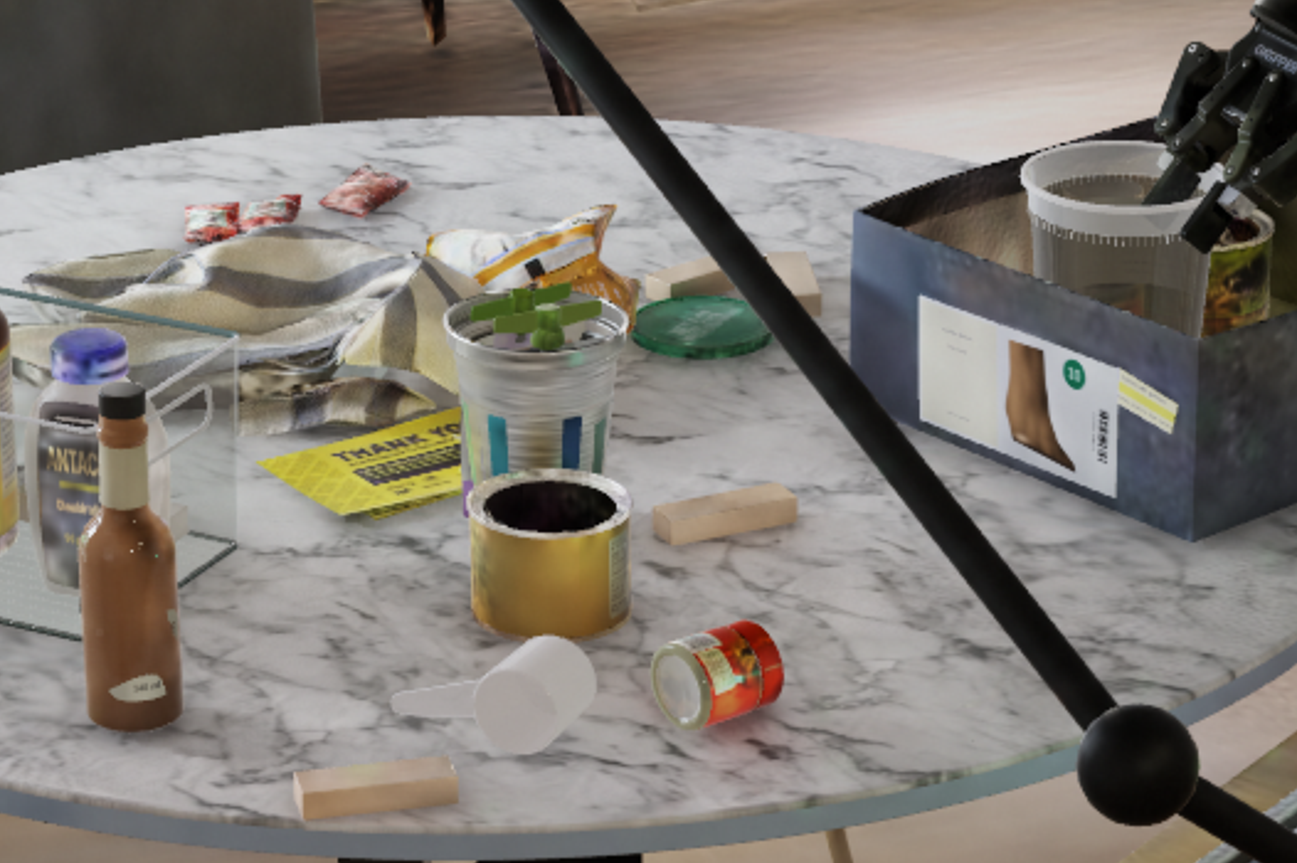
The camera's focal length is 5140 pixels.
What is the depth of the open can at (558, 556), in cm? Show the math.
True span ≈ 8.2 cm
Endpoints: (471, 556), (630, 556)
Span in the image = 630 − 471 = 159 px
Distance = focal length × true span ÷ span in the image = 5140 × 8.2 ÷ 159 = 265.1 cm
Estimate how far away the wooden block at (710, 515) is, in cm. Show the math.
True span ≈ 8.1 cm
Endpoints: (653, 527), (798, 499)
Span in the image = √((798 − 653)² + (527 − 499)²) = 148 px
Distance = focal length × true span ÷ span in the image = 5140 × 8.1 ÷ 148 = 281.3 cm
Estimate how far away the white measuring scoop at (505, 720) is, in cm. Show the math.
True span ≈ 4.4 cm
Endpoints: (486, 673), (519, 754)
Span in the image = √((519 − 486)² + (754 − 673)²) = 87 px
Distance = focal length × true span ÷ span in the image = 5140 × 4.4 ÷ 87 = 260.0 cm
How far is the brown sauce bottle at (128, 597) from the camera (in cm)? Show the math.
True span ≈ 16.2 cm
Endpoints: (119, 419), (135, 732)
Span in the image = √((135 − 119)² + (732 − 419)²) = 313 px
Distance = focal length × true span ÷ span in the image = 5140 × 16.2 ÷ 313 = 266.0 cm
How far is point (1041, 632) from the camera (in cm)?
185.5
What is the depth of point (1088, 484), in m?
2.80
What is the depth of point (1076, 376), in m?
2.78
